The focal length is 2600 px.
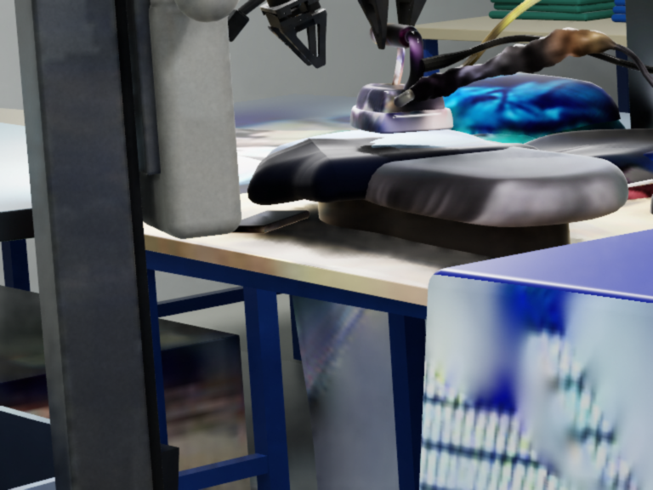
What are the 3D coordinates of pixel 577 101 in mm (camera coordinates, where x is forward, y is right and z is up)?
(4379, 424, 242)

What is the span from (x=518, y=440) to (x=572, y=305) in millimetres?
115

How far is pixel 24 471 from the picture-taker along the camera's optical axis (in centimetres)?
391.2

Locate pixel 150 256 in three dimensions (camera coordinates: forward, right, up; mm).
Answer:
(3618, -245, -16)

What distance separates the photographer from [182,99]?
3035 millimetres

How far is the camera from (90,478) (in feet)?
10.148

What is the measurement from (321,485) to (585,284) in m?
3.050

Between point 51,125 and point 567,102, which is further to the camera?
point 567,102

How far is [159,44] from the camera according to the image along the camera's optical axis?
119.10 inches

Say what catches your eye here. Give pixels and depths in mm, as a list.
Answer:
- black cable (445, 61): 3297 mm
- dark navy garment (318, 179): 3274 mm
- yellow hose (499, 26): 3329 mm
- grey padded ironing board (445, 211): 3103 mm
- black phone (290, 217): 3529 mm

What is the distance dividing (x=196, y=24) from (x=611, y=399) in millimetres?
1565

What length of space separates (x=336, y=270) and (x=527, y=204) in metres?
0.282

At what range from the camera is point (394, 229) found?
11.040 feet

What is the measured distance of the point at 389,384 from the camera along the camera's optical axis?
4351 mm

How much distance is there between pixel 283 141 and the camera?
4583mm

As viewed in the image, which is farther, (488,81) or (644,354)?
(488,81)

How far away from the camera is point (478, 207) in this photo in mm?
3035

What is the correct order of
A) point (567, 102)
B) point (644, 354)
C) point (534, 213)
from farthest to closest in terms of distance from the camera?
point (567, 102) > point (534, 213) > point (644, 354)
